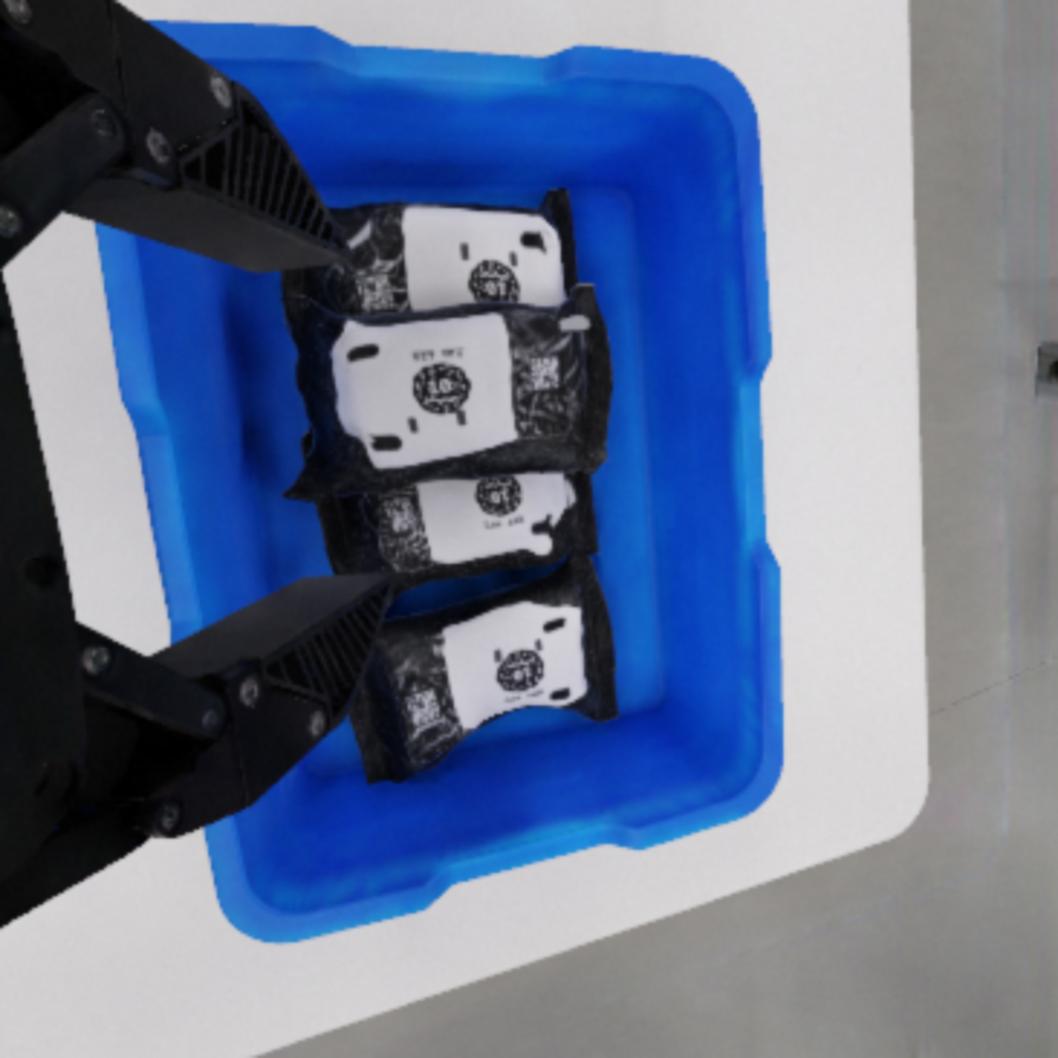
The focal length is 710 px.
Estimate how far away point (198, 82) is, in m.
0.121
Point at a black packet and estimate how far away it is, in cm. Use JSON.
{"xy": [365, 368], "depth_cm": 26.3}
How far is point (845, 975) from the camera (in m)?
1.529
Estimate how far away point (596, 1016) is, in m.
1.347
